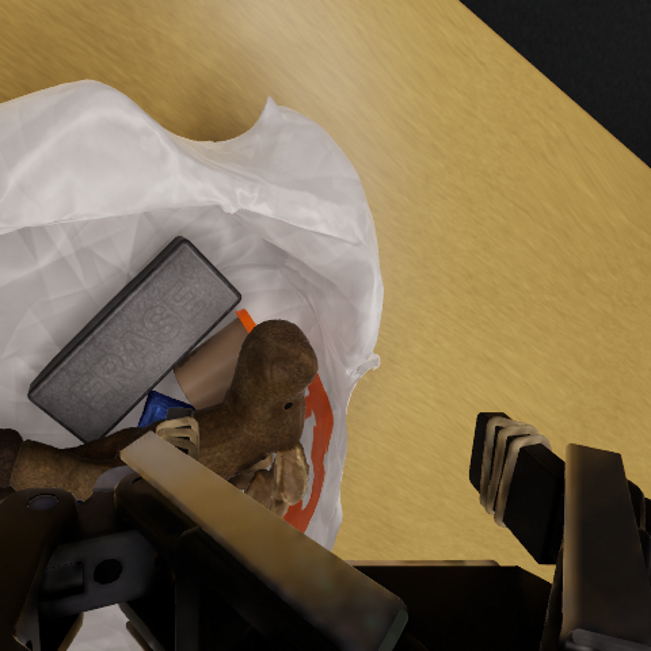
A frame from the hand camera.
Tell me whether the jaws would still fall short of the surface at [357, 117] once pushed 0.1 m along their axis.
Yes.
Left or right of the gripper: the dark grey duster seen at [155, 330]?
left
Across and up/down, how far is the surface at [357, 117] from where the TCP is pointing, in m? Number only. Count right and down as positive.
[0.057, -0.106]
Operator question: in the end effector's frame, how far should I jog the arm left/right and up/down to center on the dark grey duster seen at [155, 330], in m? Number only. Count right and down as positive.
[-0.067, 0.013]
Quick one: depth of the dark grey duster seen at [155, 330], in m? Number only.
0.324
